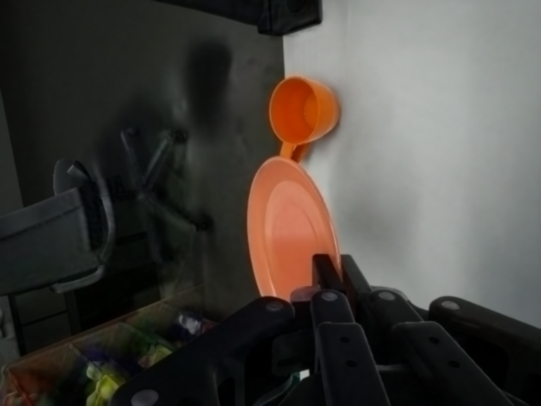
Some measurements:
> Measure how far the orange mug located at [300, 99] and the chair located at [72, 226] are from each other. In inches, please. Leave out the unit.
53.8
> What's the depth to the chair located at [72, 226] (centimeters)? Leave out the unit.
146.0
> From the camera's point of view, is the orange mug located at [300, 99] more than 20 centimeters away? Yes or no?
Yes.
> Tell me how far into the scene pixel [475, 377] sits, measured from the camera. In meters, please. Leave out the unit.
0.082
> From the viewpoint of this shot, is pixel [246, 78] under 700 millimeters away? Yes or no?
No.
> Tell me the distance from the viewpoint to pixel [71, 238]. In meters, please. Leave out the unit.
1.453
